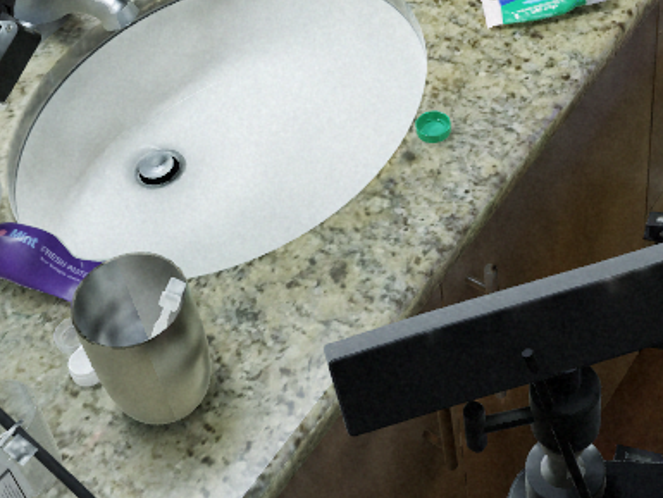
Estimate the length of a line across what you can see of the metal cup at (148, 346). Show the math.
Physical size ≈ 12.4 cm
Opposite edges: (110, 258), (179, 418)
Size in the image = √((179 − 110)² + (418 − 258)²) = 174 px
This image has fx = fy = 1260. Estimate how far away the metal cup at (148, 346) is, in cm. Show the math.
Depth = focal length × physical size / size in the image = 1260 × 12.4 / 174 = 89.8 cm
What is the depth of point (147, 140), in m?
1.340
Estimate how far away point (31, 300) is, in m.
1.006
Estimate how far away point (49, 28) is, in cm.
122.8
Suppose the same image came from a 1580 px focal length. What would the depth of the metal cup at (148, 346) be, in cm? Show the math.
Depth = focal length × physical size / size in the image = 1580 × 12.4 / 174 = 112.6 cm
